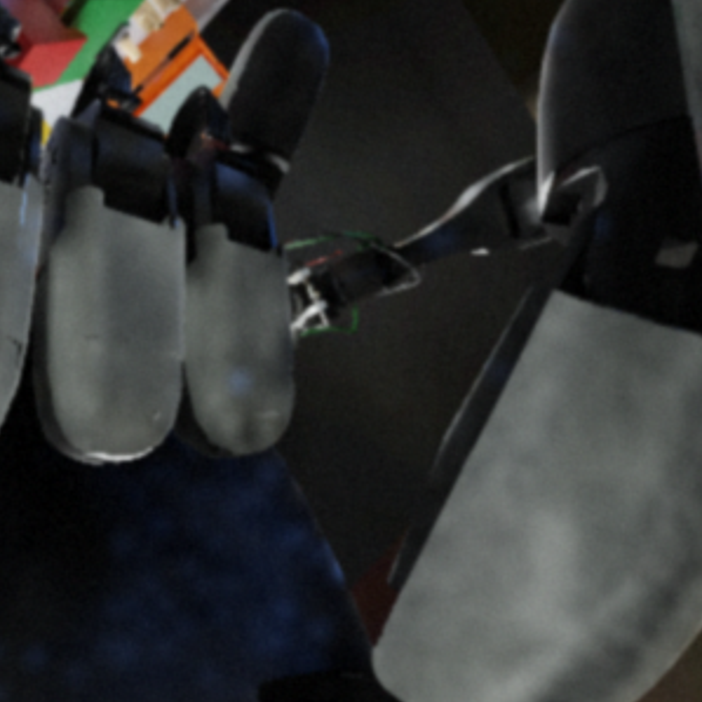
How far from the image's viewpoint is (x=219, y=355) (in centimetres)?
7.3

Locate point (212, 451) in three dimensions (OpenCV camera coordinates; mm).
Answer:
(-20, 14, 76)

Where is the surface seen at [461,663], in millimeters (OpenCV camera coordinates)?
(10, 32, 61)

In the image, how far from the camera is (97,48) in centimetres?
18.2

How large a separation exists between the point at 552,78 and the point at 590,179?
0.056 feet

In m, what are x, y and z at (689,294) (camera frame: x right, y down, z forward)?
(0.031, -0.005, 0.066)

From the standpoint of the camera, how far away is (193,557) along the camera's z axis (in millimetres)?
85

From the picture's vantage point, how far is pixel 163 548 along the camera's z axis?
8.3cm

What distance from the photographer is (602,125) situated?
0.251 ft

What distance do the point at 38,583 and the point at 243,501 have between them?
0.04 meters

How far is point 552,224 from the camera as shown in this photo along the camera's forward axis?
0.302ft

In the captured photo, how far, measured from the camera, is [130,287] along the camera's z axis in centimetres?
6.3

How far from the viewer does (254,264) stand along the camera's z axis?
0.08 meters

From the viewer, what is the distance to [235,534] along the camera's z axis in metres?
0.09

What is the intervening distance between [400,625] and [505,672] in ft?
0.04

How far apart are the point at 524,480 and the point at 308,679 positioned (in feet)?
0.16

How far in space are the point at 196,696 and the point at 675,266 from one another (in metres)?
0.07
